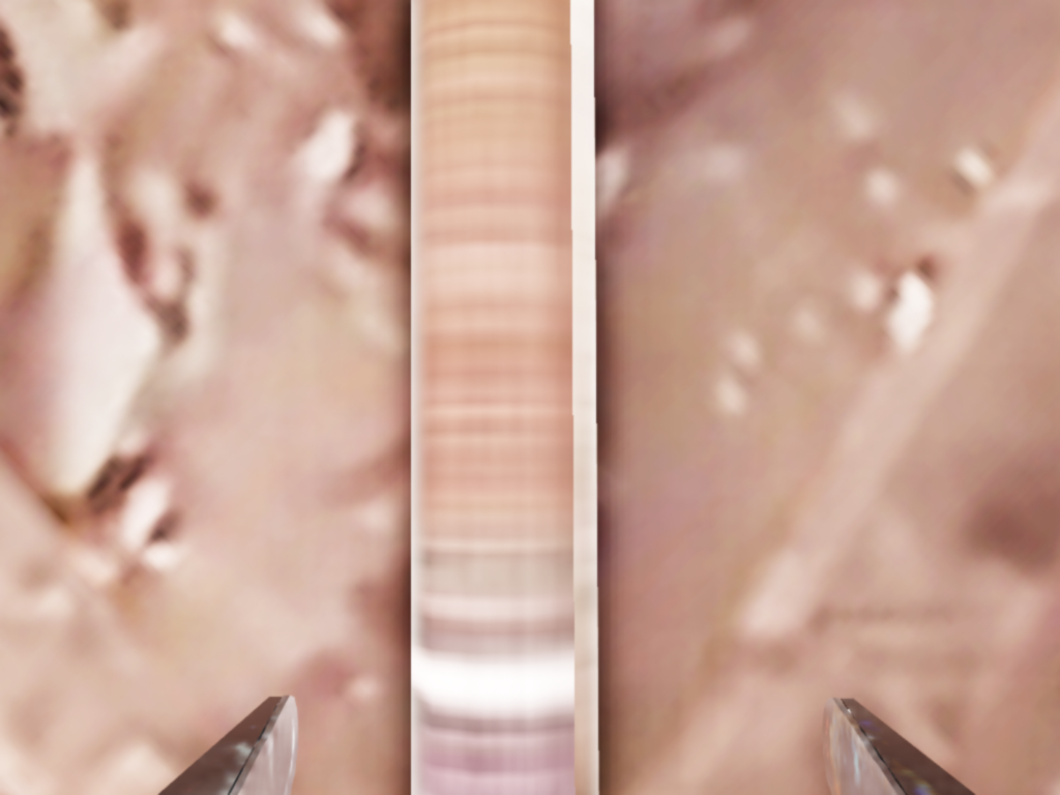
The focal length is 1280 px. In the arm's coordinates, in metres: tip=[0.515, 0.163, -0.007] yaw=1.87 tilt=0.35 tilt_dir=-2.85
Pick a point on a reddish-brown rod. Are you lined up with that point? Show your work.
Reddish-brown rod: at (522, 344)
Going straight down, the gripper lands at: (555, 681)
Gap right in the image ≈ -0.003 m
Gap up in the image ≈ 0.037 m
Image right, in the arm's axes = (cos(yaw), sin(yaw)) = (cos(1.87), sin(1.87)) = (-0.295, 0.956)
Image up, in the arm's axes = (-sin(yaw), cos(yaw)) = (-0.956, -0.295)
Move = gap right × image right + gap up × image up = -0.003 × (-0.295, 0.956) + 0.037 × (-0.956, -0.295) = (-0.034, -0.014) m
New position = tip + move = (0.515, 0.163) + (-0.034, -0.014) = (0.481, 0.149) m
Distance to move = √((-0.034)² + (-0.014)²) = 0.037 m
Lined up (within 0.02 m)? 0.037 ≥ 0.02, so no
